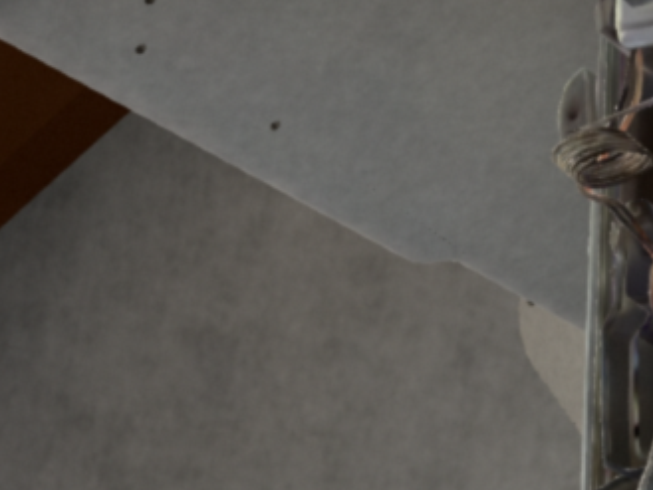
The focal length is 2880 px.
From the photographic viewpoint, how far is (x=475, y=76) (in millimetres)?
1095

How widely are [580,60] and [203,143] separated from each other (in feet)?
0.52

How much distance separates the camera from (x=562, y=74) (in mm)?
1117

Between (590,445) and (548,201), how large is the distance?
0.43m

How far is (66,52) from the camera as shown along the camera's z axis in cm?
99.3

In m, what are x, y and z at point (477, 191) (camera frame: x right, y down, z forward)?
(0.060, -0.021, 1.141)

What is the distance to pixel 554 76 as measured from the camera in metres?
1.12

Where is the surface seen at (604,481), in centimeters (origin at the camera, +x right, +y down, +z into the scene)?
(7.1, 6.0, 73.3)

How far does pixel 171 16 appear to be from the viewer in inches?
39.51

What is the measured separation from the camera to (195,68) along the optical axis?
102.6cm

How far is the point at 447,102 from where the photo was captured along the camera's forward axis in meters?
1.10

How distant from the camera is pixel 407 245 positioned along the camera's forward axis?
114.5 cm

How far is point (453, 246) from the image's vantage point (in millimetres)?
1158

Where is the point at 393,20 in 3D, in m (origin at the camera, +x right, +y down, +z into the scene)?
(0.025, -0.082, 1.055)
